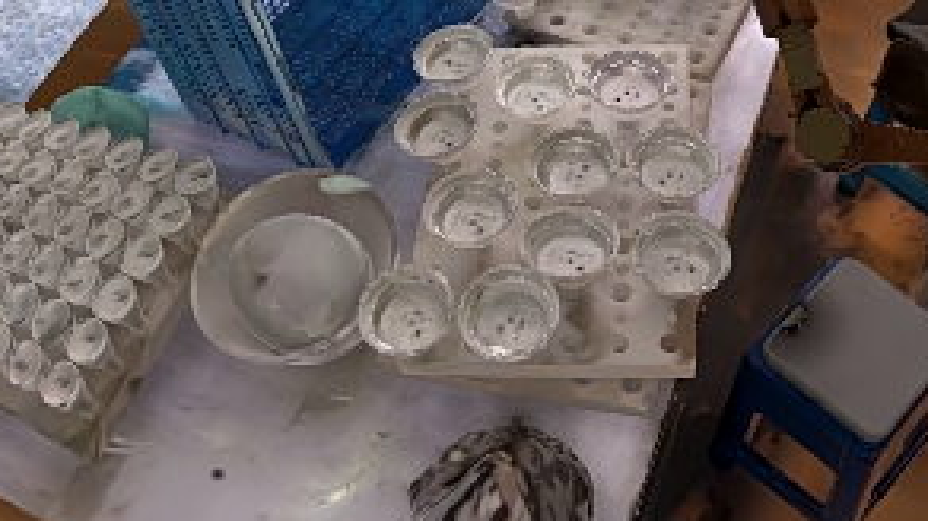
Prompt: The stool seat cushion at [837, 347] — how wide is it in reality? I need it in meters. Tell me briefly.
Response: 0.25 m wide.

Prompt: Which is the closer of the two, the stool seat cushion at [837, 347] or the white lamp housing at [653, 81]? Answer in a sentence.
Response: It's the white lamp housing.

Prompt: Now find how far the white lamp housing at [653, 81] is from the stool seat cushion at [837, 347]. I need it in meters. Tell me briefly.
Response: ~0.54 m

